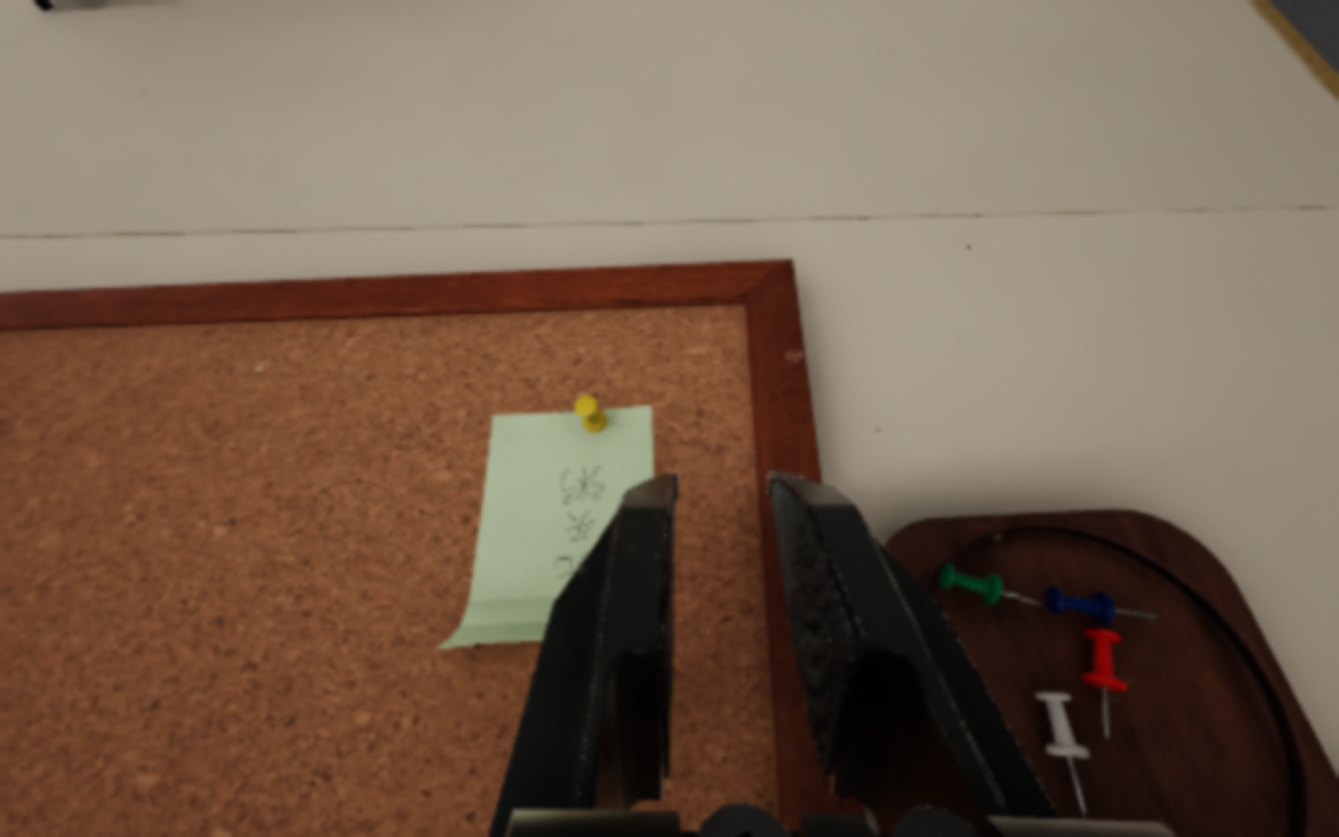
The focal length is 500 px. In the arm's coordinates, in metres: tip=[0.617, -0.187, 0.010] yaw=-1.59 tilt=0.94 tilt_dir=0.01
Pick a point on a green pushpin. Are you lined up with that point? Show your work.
Green pushpin: pixel (992, 595)
Where the gripper would land if lowered straight down: (718, 530)
Error right in the picture ≈ 0.067 m
Error up in the picture ≈ -0.018 m
Picture right, in the arm's axes = (cos(yaw), sin(yaw)) = (cos(-1.59), sin(-1.59)) = (-0.019, -1.000)
Picture up, in the arm's axes = (-sin(yaw), cos(yaw)) = (1.000, -0.019)
Move = error right × picture right + error up × picture up = 0.067 × (-0.019, -1.000) + (-0.018) × (1.000, -0.019) = (-0.019, -0.067) m
Target = tip + move = (0.617, -0.187) + (-0.019, -0.067) = (0.598, -0.254) m
Distance to move = √((-0.019)² + (-0.067)²) = 0.070 m
Lined up (within 0.02 m)? 0.070 ≥ 0.02, so no
